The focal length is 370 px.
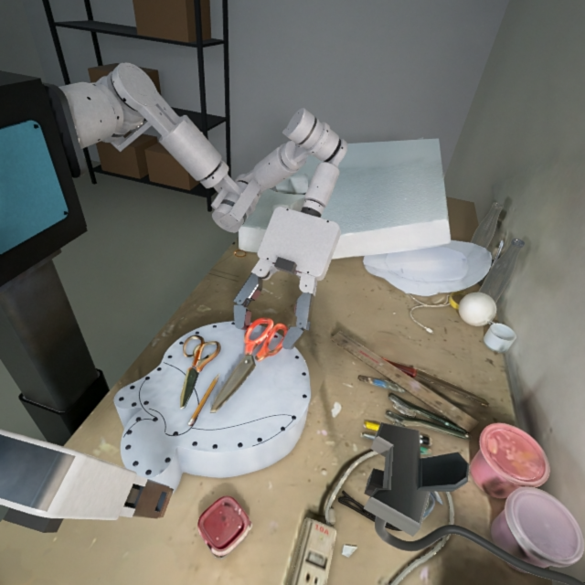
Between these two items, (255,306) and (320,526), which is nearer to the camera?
(320,526)

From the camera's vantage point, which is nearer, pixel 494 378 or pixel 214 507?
pixel 214 507

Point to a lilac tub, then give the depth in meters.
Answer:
(520, 523), 0.588 meters

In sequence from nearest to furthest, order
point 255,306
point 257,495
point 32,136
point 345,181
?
1. point 32,136
2. point 257,495
3. point 255,306
4. point 345,181

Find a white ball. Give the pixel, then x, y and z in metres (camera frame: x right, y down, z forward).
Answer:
(480, 305), at (0.528, 0.037, 1.028)

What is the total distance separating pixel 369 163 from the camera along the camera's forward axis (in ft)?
4.203

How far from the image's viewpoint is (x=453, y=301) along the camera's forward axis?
1.145 metres

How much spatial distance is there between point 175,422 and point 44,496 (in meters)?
0.452

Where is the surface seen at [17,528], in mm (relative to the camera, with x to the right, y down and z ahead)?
(-454, 390, 605)

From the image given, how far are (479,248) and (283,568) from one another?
3.667ft

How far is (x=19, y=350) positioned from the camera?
0.742m

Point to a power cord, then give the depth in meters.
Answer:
(411, 568), 0.605 meters

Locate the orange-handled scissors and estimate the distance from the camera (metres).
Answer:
(244, 365), 0.737 metres

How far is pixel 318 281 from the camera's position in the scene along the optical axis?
1.188 meters

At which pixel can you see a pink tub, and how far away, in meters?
[526,462], 0.671 meters

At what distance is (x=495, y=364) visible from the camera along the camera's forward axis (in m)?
0.981

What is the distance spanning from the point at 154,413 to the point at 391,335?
0.651 m

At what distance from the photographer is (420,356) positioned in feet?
3.206

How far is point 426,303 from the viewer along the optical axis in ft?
3.789

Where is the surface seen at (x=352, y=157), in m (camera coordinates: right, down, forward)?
(0.220, -0.494, 1.341)

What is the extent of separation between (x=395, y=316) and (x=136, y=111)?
0.864 meters

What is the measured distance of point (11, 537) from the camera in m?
0.595
